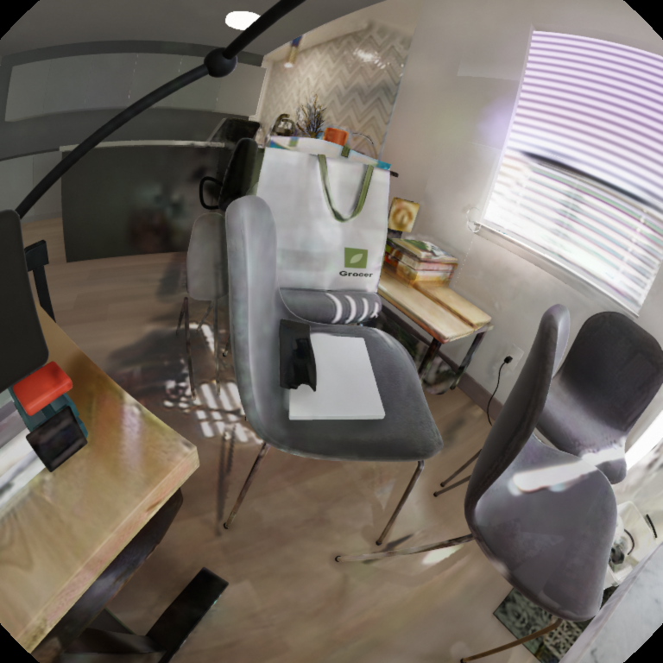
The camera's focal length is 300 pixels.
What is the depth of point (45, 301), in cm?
25.9
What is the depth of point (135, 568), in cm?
14.9
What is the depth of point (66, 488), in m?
0.124
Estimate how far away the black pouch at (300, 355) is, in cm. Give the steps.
Real size: about 8.1 cm
Edge pixels: (279, 355), (314, 355)
Size in the image = 314 - 279 = 35 px
Depth = focal length * real size / size in the image = 300 * 8.1 / 35 = 69.4 cm
